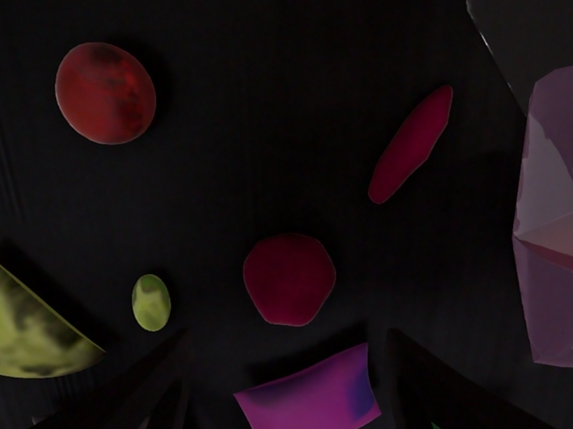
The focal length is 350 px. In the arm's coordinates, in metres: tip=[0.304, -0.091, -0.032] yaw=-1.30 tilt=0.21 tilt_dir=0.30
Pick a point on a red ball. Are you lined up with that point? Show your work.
Red ball: pixel (94, 86)
Spot straight below the gripper: (288, 305)
Gap right in the image ≈ -0.063 m
Gap up in the image ≈ 0.081 m
Image right, in the arm's axes = (cos(yaw), sin(yaw)) = (cos(-1.30), sin(-1.30)) = (0.267, -0.964)
Image up, in the arm's axes = (-sin(yaw), cos(yaw)) = (0.964, 0.267)
Move = gap right · image right + gap up · image up = -0.063 · (0.267, -0.964) + 0.081 · (0.964, 0.267) = (0.061, 0.082) m
Goal = tip + move = (0.304, -0.091) + (0.061, 0.082) = (0.365, -0.009) m
Distance to move = √(0.061² + 0.082²) = 0.102 m
Lined up (within 0.02 m)? 0.102 ≥ 0.02, so no
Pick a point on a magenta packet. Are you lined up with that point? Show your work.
Magenta packet: pixel (338, 390)
Spot straight below the gripper: (288, 305)
Gap right in the image ≈ 0.023 m
Gap up in the image ≈ -0.042 m
Image right, in the arm's axes = (cos(yaw), sin(yaw)) = (cos(-1.30), sin(-1.30)) = (0.267, -0.964)
Image up, in the arm's axes = (-sin(yaw), cos(yaw)) = (0.964, 0.267)
Move = gap right · image right + gap up · image up = 0.023 · (0.267, -0.964) + (-0.042) · (0.964, 0.267) = (-0.034, -0.033) m
Goal = tip + move = (0.304, -0.091) + (-0.034, -0.033) = (0.270, -0.124) m
Distance to move = √((-0.034)² + (-0.033)²) = 0.047 m
Lined up (within 0.02 m)? 0.047 ≥ 0.02, so no
